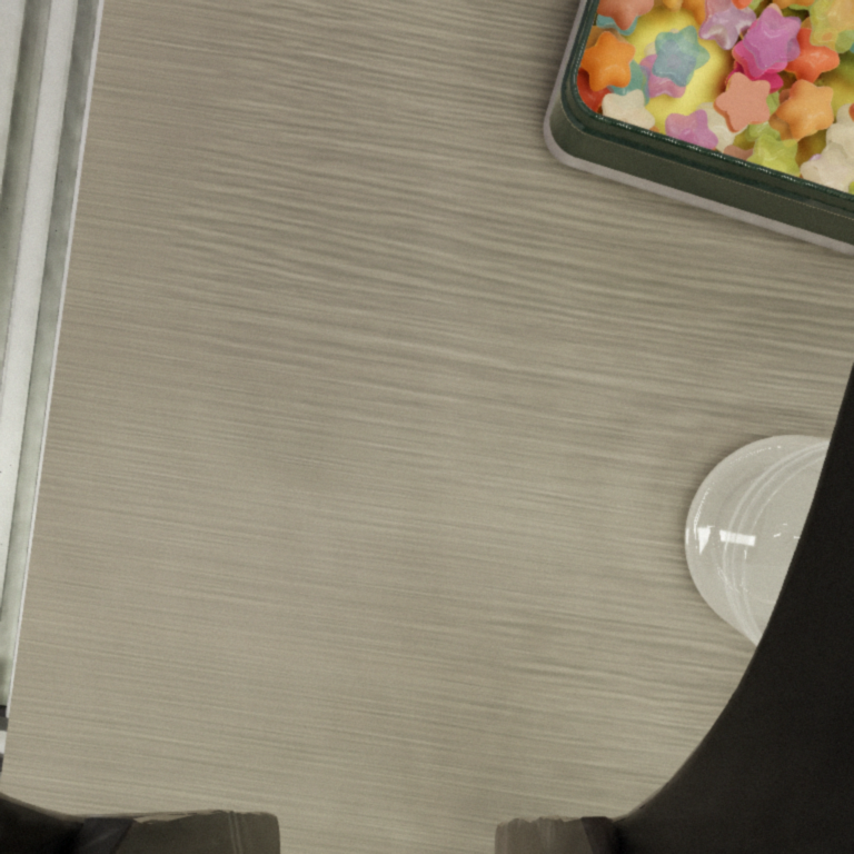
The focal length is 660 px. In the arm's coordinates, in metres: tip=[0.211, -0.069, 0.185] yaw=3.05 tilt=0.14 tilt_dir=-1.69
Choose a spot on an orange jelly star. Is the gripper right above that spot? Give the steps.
Orange jelly star: pixel (603, 56)
Spot straight below the gripper: (408, 549)
Gap right in the image ≈ 0.070 m
Gap up in the image ≈ 0.183 m
Image right, in the arm's axes = (cos(yaw), sin(yaw)) = (cos(3.05), sin(3.05)) = (-0.996, 0.091)
Image up, in the arm's axes = (-sin(yaw), cos(yaw)) = (-0.091, -0.996)
Move = gap right × image right + gap up × image up = 0.070 × (-0.996, 0.091) + 0.183 × (-0.091, -0.996) = (-0.086, -0.176) m
Goal = tip + move = (0.211, -0.069) + (-0.086, -0.176) = (0.125, -0.245) m
Length of the move = √((-0.086)² + (-0.176)²) = 0.196 m
Lined up (within 0.02 m)? 0.196 ≥ 0.02, so no
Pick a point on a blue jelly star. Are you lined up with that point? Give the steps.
Blue jelly star: pixel (678, 63)
Spot straight below the gripper: (408, 549)
Gap right in the image ≈ 0.097 m
Gap up in the image ≈ 0.180 m
Image right, in the arm's axes = (cos(yaw), sin(yaw)) = (cos(3.05), sin(3.05)) = (-0.996, 0.091)
Image up, in the arm's axes = (-sin(yaw), cos(yaw)) = (-0.091, -0.996)
Move = gap right × image right + gap up × image up = 0.097 × (-0.996, 0.091) + 0.180 × (-0.091, -0.996) = (-0.113, -0.170) m
Goal = tip + move = (0.211, -0.069) + (-0.113, -0.170) = (0.098, -0.239) m
Length of the move = √((-0.113)² + (-0.170)²) = 0.204 m
Lined up (within 0.02 m)? 0.204 ≥ 0.02, so no
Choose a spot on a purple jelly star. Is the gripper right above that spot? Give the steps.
Purple jelly star: pixel (776, 28)
Spot straight below the gripper: (408, 549)
Gap right in the image ≈ 0.132 m
Gap up in the image ≈ 0.193 m
Image right, in the arm's axes = (cos(yaw), sin(yaw)) = (cos(3.05), sin(3.05)) = (-0.996, 0.091)
Image up, in the arm's axes = (-sin(yaw), cos(yaw)) = (-0.091, -0.996)
Move = gap right × image right + gap up × image up = 0.132 × (-0.996, 0.091) + 0.193 × (-0.091, -0.996) = (-0.149, -0.180) m
Goal = tip + move = (0.211, -0.069) + (-0.149, -0.180) = (0.062, -0.249) m
Length of the move = √((-0.149)² + (-0.180)²) = 0.234 m
Lined up (within 0.02 m)? 0.234 ≥ 0.02, so no
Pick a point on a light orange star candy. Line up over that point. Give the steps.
Light orange star candy: pixel (807, 107)
Spot straight below the gripper: (408, 549)
Gap right in the image ≈ 0.144 m
Gap up in the image ≈ 0.165 m
Image right, in the arm's axes = (cos(yaw), sin(yaw)) = (cos(3.05), sin(3.05)) = (-0.996, 0.091)
Image up, in the arm's axes = (-sin(yaw), cos(yaw)) = (-0.091, -0.996)
Move = gap right × image right + gap up × image up = 0.144 × (-0.996, 0.091) + 0.165 × (-0.091, -0.996) = (-0.158, -0.151) m
Goal = tip + move = (0.211, -0.069) + (-0.158, -0.151) = (0.053, -0.220) m
Length of the move = √((-0.158)² + (-0.151)²) = 0.219 m
Lined up already (within 0.02 m)? 0.219 ≥ 0.02, so no
